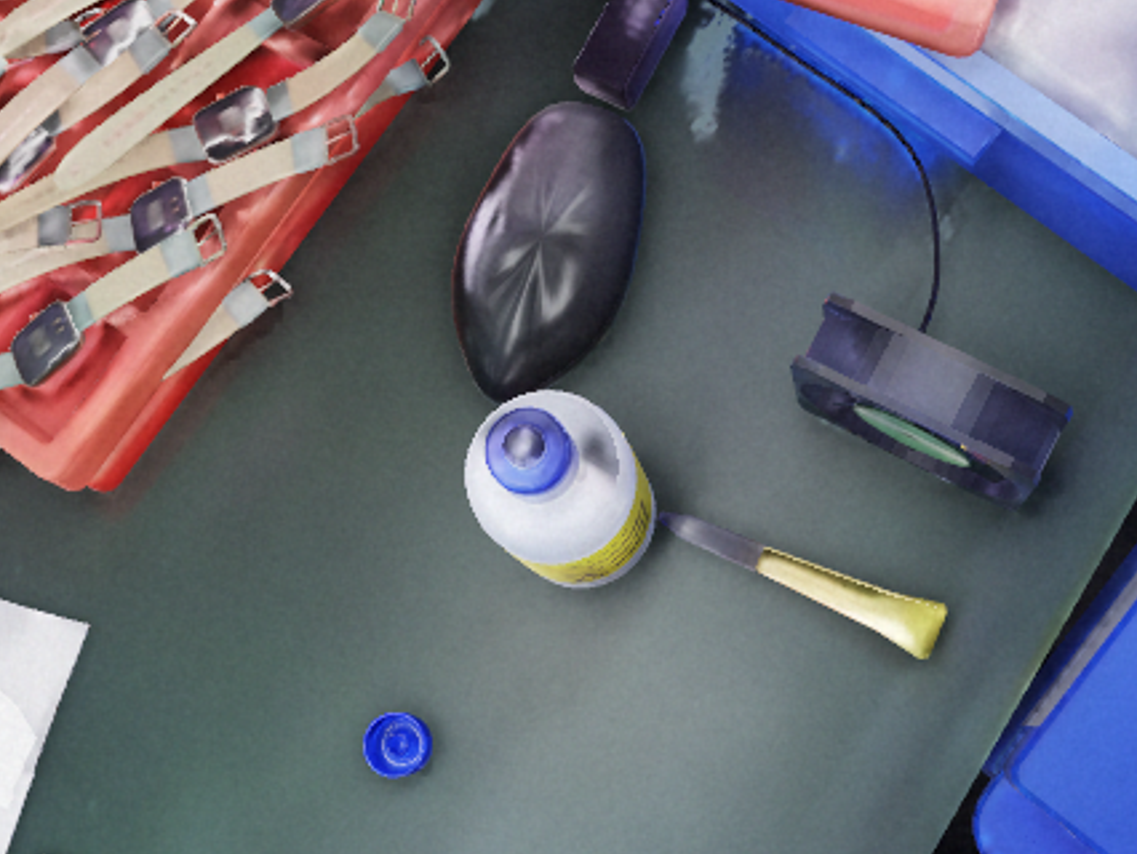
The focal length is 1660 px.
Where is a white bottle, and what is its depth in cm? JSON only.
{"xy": [585, 548], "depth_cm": 76.4}
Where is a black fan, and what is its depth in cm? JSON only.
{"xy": [879, 366], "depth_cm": 75.2}
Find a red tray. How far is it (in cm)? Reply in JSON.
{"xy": [449, 20], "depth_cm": 92.9}
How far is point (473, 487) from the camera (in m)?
0.757
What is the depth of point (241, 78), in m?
0.903
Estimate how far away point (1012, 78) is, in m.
0.749
